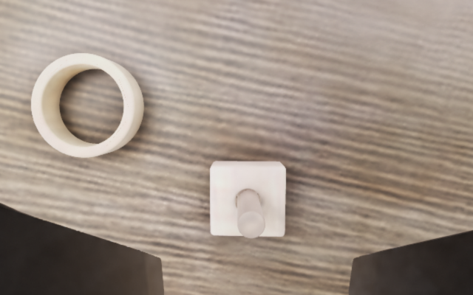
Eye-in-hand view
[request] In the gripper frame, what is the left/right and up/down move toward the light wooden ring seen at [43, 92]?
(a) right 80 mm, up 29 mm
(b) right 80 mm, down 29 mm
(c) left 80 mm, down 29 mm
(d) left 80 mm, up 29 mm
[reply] (d) left 80 mm, up 29 mm
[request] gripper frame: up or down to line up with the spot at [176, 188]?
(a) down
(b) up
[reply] (a) down
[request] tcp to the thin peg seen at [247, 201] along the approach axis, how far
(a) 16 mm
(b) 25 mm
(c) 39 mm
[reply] (c) 39 mm
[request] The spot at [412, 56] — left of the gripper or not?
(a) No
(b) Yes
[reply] (a) No
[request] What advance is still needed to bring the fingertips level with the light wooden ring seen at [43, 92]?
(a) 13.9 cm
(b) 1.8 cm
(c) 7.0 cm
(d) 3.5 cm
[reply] (c) 7.0 cm
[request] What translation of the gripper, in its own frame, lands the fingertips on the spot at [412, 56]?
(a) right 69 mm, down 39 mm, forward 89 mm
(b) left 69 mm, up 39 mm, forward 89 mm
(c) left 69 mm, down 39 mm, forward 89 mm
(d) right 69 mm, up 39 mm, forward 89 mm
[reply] (d) right 69 mm, up 39 mm, forward 89 mm
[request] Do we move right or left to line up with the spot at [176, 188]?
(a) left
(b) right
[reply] (a) left
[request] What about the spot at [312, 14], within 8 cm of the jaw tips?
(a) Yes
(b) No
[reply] (b) No
